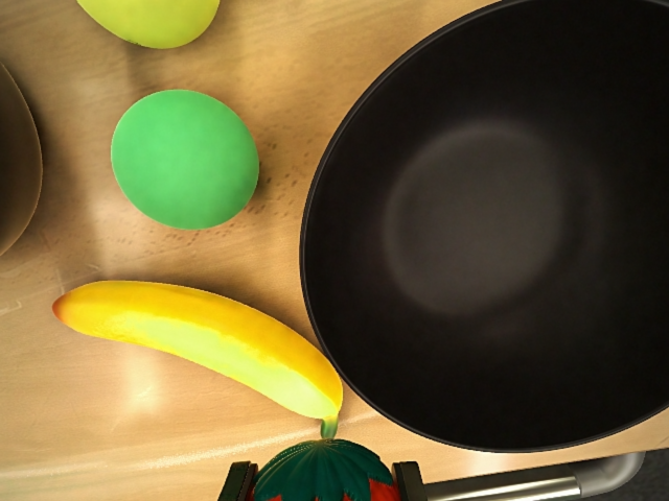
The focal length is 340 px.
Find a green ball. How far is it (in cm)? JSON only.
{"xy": [178, 173], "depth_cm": 12.8}
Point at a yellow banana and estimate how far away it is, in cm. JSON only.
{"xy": [296, 363], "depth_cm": 17.7}
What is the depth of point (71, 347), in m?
0.22
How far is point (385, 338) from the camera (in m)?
0.18
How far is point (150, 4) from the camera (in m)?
0.12
